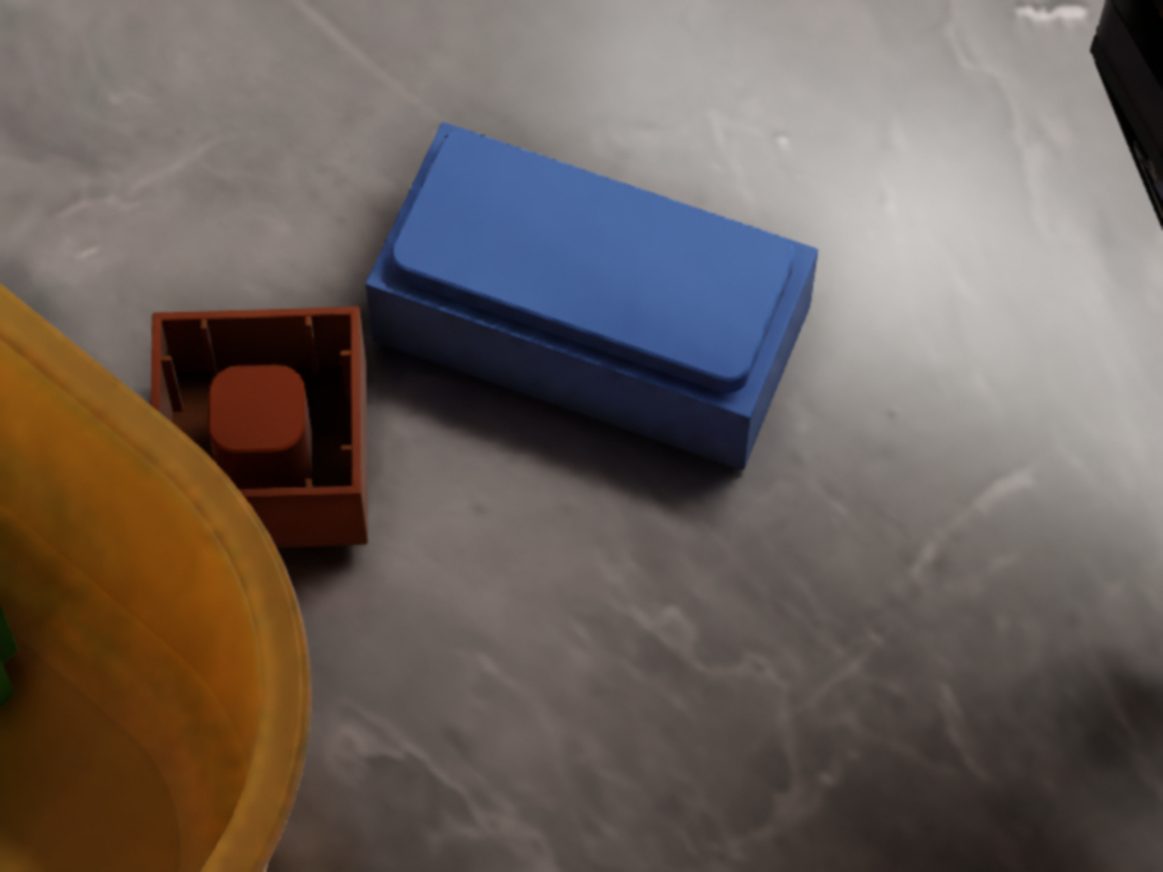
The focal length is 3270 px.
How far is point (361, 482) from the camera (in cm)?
49.0
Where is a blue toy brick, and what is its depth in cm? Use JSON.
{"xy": [492, 253], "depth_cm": 50.6}
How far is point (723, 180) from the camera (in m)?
0.541
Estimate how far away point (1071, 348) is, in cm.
52.7
